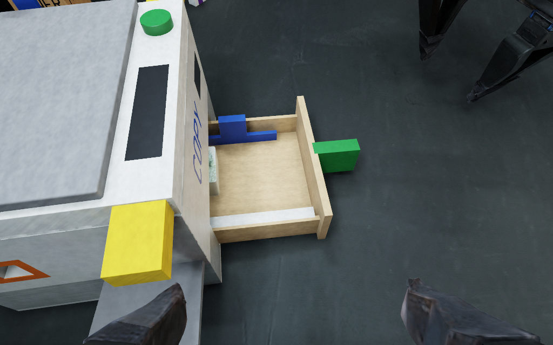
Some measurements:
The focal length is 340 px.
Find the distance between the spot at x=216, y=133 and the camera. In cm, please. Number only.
32.1

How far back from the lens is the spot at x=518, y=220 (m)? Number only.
0.275

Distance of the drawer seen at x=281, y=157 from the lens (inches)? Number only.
12.4

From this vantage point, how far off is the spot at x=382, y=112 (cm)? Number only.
34.7

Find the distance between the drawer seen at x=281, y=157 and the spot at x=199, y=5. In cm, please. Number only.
29.4

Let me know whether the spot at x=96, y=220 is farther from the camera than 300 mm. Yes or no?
No

